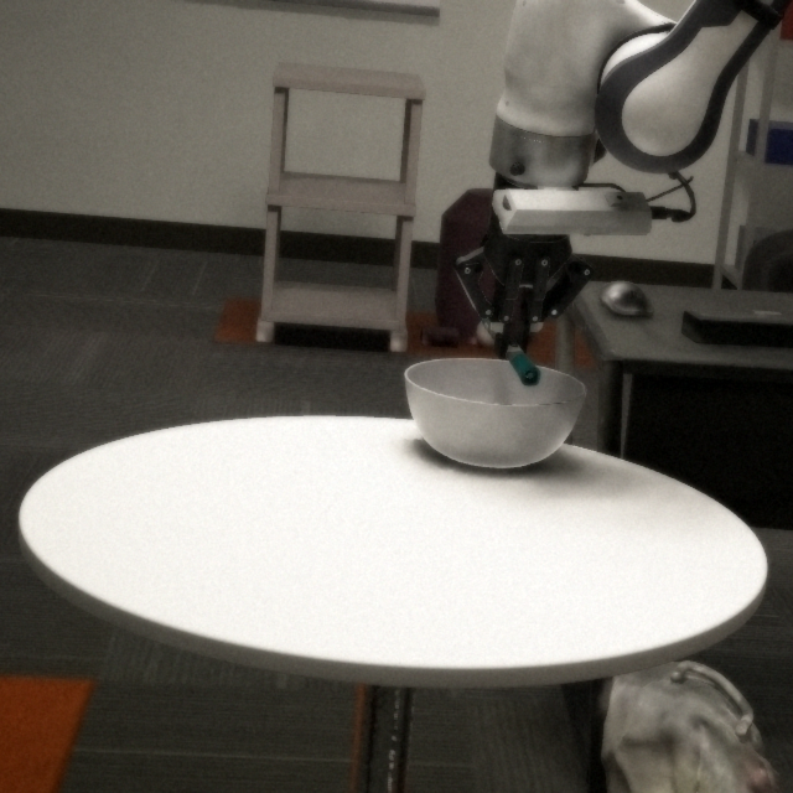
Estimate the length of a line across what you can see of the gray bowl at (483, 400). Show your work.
True size ≈ 15.3 cm
Edges: (408, 406), (575, 420)
Size in pixels = √((575 - 408)² + (420 - 406)²) = 168 px
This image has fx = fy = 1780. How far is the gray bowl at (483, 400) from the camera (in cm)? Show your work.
Depth = focal length × true size / size in pixels = 1780 × 15.3 / 168 = 162.1 cm
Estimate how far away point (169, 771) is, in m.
2.541
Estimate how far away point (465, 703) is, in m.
2.865
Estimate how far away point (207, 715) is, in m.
2.728
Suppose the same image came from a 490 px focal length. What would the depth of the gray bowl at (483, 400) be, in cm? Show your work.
Depth = focal length × true size / size in pixels = 490 × 15.3 / 168 = 44.6 cm
